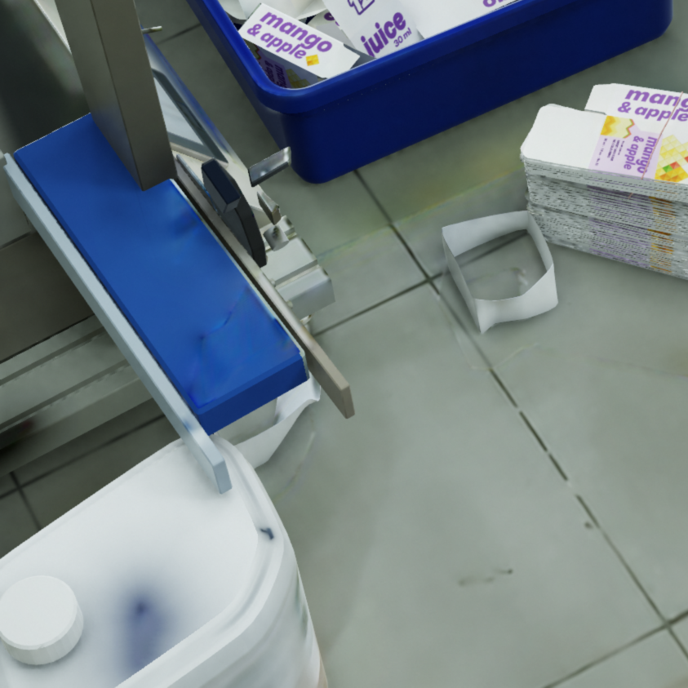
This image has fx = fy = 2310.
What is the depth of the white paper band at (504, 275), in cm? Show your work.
Real size: about 9.6 cm
Opposite edges: (485, 217), (519, 319)
Size in pixels = sqrt((519 - 485)^2 + (319 - 217)^2) = 108 px
Depth = focal length * real size / size in pixels = 2310 * 9.6 / 108 = 205.3 cm
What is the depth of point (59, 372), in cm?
190.3
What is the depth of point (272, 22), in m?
2.070
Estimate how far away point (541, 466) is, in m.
1.903
